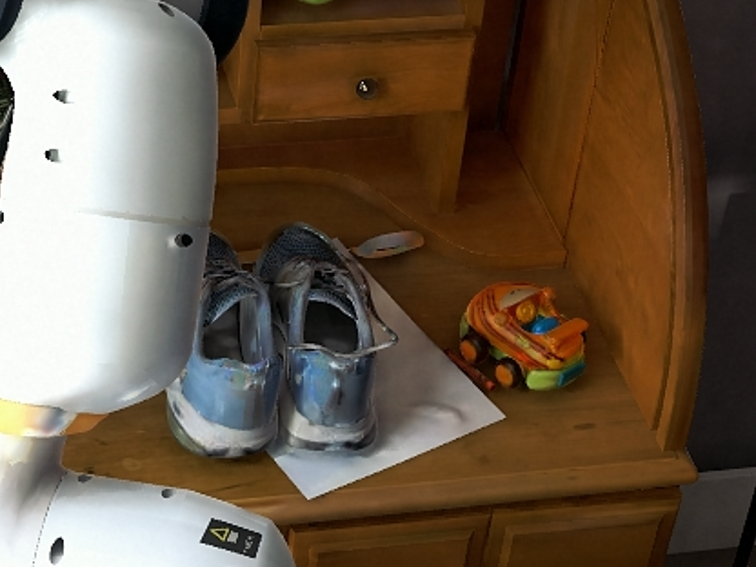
Quick check: width of the orange toy car in meters?

0.12 metres.

How far back from the lens is the sneaker seen at [315, 275] in meters?

1.65 metres.

How far away does the orange toy car sit from the point where this was shot in meters?

1.70 metres.

